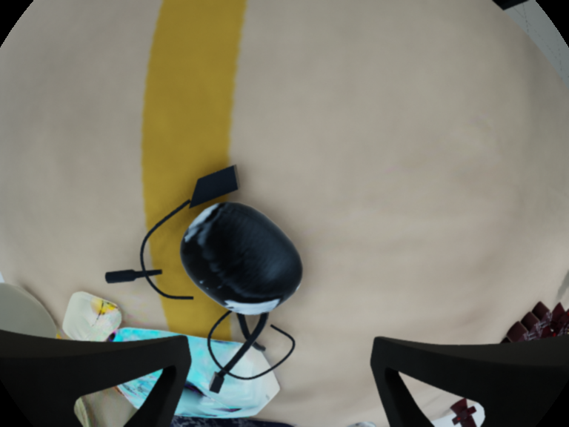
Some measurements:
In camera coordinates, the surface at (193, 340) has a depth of 6.0 inches.
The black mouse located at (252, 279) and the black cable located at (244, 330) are 2.2 inches apart.
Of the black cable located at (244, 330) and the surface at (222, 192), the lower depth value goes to the surface at (222, 192).
